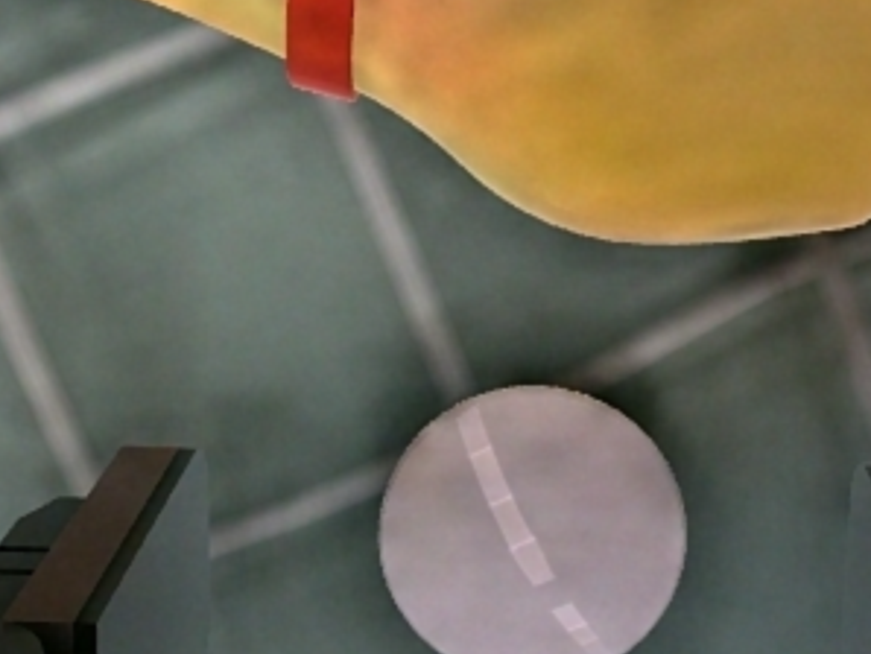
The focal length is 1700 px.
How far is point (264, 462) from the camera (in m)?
0.17
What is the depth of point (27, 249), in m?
0.17
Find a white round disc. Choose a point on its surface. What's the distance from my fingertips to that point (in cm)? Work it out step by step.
Where the fingertips would meet: at (528, 565), depth ≈ 15.3 cm
White round disc: at (571, 518), depth ≈ 16.0 cm
Ahead = object depth − fingertip depth = 16.0 − 15.3 = 0.7 cm
Right of the fingertips ≈ 0.4 cm
Down from the fingertips ≈ -0.3 cm
Total distance = √(ahead² + right² + down²) = √(0.7² + 0.4² + (-0.3)²) = 0.9 cm
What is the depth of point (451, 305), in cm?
16.8
